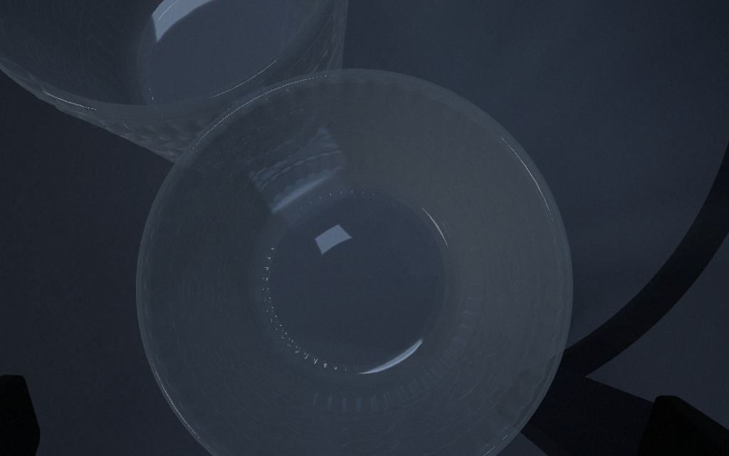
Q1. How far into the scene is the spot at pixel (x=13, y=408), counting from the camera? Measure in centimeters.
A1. It's about 10.1 cm away.

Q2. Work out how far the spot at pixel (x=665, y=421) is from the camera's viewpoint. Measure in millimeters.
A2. Somewhere near 102 mm.

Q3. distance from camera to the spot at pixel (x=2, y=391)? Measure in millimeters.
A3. It's about 97 mm away.

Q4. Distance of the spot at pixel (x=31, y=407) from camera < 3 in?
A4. no

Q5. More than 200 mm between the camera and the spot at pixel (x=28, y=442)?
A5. no

